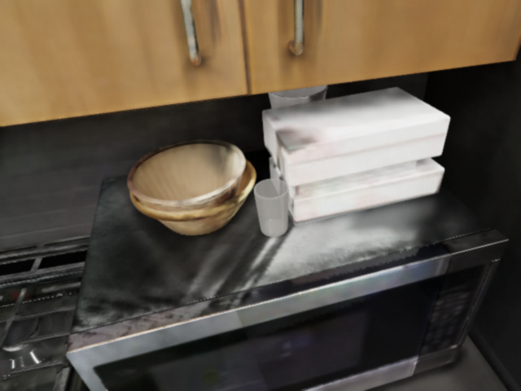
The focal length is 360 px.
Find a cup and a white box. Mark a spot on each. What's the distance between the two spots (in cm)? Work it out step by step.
Cup: pixel (273, 215), depth ≈ 47.1 cm
White box: pixel (339, 155), depth ≈ 46.4 cm
Gap across the image ≈ 11.4 cm
Depth gap = 47.1 − 46.4 = 0.7 cm
Straight-line distance = √(gap across the image² + depth gap²) = √(11.4² + 0.7²) = 11.4 cm
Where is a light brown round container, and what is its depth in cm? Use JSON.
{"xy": [188, 175], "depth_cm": 56.3}
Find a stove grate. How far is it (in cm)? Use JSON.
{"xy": [63, 375], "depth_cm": 59.7}
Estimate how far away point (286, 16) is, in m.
0.381
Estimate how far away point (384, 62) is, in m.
0.427
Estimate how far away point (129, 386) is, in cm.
43.9
